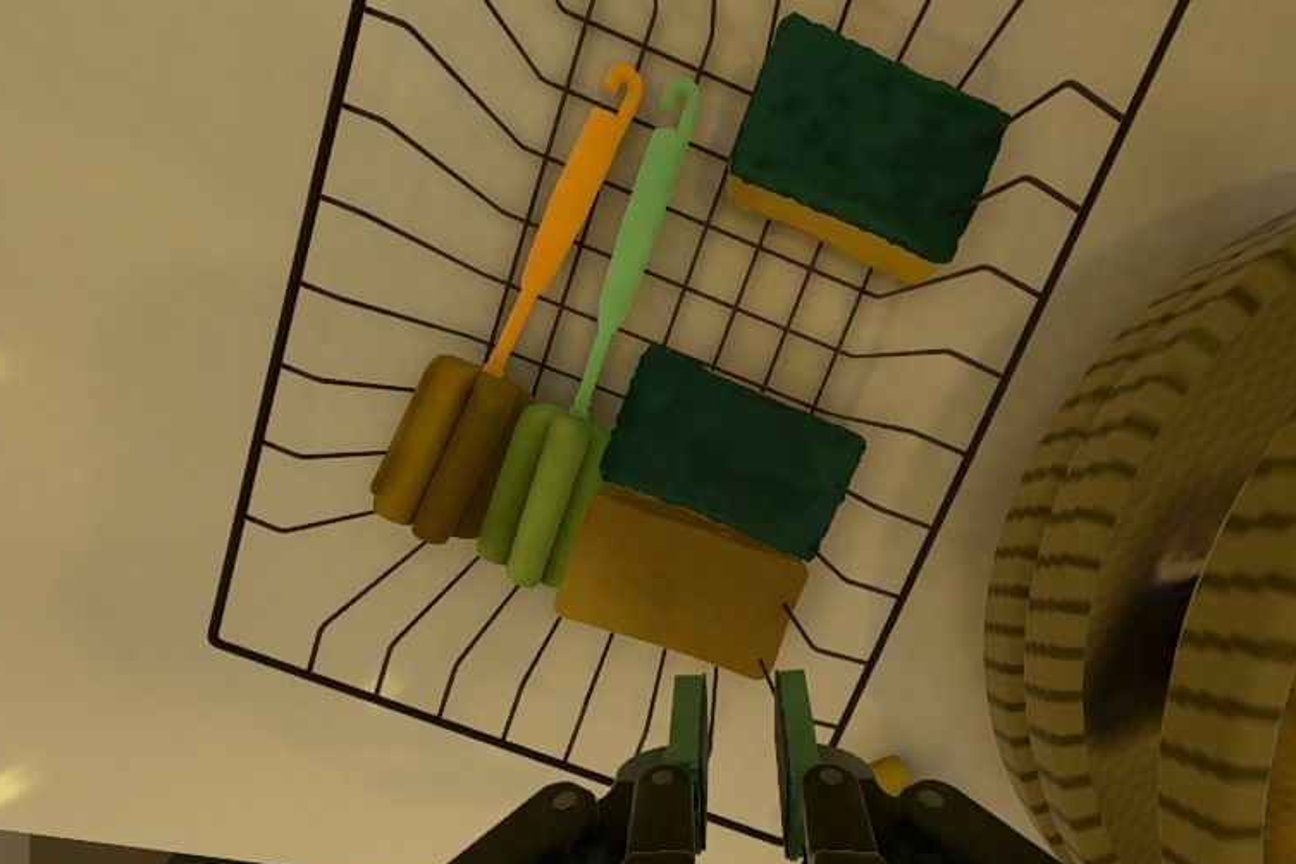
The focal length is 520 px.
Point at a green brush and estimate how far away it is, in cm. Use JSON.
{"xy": [548, 477], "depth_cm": 22.7}
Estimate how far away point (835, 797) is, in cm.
10.0
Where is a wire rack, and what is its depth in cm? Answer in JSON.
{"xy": [334, 102], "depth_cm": 17.7}
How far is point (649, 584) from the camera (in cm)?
24.8
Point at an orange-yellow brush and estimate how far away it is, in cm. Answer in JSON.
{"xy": [472, 408], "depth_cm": 22.7}
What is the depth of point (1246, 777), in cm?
14.6
